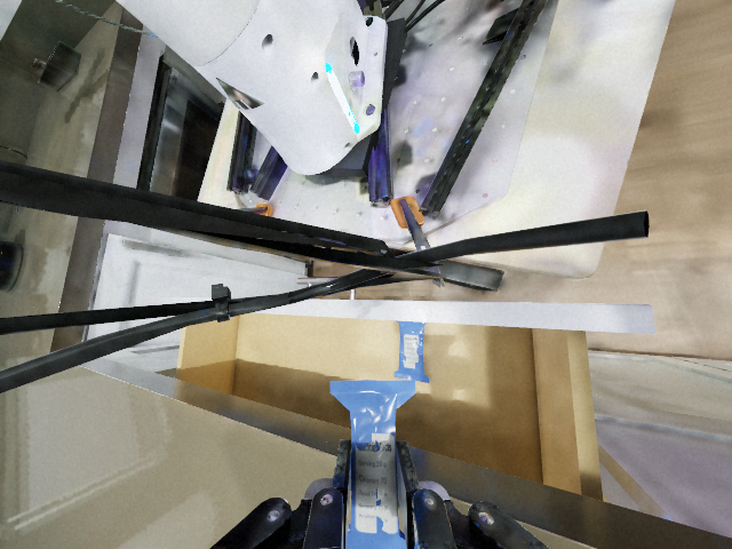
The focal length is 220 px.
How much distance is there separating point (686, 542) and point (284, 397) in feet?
1.442

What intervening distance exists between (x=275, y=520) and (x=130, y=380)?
39.5 centimetres

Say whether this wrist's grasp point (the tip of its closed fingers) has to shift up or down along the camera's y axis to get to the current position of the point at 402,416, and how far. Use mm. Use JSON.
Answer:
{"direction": "down", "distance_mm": 101}

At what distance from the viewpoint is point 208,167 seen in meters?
0.492

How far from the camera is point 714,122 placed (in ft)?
2.431

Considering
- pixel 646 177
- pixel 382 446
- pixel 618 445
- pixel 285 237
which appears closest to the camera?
pixel 285 237

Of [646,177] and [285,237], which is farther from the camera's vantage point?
[646,177]

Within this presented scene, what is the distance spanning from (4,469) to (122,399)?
1.616ft

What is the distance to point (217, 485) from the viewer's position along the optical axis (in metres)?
0.213

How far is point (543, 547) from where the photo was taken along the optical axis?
6.7 cm

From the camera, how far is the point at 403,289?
109.4 centimetres

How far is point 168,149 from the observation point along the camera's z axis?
25.66 inches

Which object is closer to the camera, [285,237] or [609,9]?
[285,237]

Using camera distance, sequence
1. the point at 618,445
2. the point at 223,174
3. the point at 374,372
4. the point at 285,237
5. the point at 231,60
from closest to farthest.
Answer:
the point at 285,237 < the point at 231,60 < the point at 618,445 < the point at 374,372 < the point at 223,174

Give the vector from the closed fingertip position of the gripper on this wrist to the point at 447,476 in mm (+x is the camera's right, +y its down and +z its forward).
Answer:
(53, 36, 27)

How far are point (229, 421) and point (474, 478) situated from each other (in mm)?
222

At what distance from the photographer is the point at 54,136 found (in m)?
0.652

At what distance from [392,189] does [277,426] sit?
0.294m

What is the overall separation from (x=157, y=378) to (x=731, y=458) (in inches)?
25.92

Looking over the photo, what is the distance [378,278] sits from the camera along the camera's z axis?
0.273 ft

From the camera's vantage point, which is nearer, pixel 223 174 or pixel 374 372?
pixel 374 372

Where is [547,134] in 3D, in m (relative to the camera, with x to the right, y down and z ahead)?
(0.199, -0.154, 0.240)

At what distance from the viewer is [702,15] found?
0.788m

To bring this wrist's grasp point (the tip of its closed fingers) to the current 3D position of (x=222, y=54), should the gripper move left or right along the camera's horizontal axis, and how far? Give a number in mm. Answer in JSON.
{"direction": "left", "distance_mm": 117}

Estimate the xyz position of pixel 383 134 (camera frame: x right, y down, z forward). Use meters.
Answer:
(0.023, -0.179, 0.278)

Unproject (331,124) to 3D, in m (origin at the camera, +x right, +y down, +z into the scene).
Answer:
(-0.039, -0.170, 0.247)

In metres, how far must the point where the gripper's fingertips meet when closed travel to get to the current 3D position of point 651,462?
0.260
